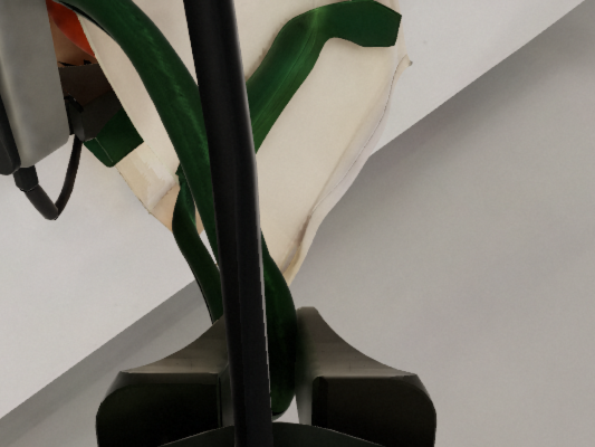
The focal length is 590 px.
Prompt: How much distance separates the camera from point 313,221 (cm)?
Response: 39.6

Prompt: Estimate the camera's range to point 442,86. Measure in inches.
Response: 24.8

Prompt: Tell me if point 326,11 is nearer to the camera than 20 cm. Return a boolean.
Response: false

